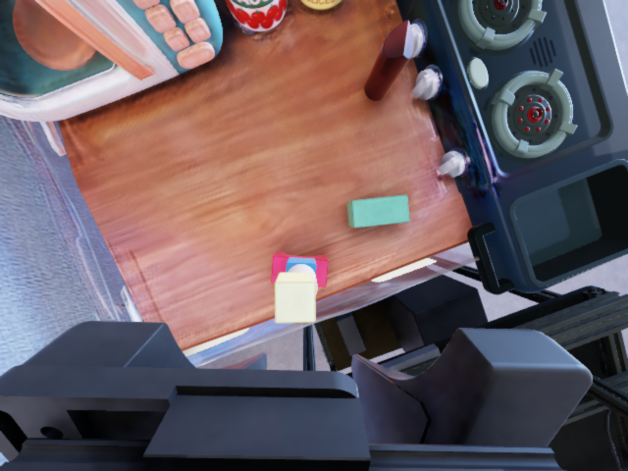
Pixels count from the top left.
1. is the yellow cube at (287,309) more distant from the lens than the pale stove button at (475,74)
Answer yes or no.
No.
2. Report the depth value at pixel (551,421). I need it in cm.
I'd say 4.7 centimetres.
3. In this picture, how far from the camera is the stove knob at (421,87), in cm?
25.2 centimetres.
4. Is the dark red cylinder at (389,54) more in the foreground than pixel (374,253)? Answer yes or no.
Yes.
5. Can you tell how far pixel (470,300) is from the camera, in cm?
Looks like 52.7 centimetres.
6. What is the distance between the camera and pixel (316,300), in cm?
Approximately 28.8 centimetres.
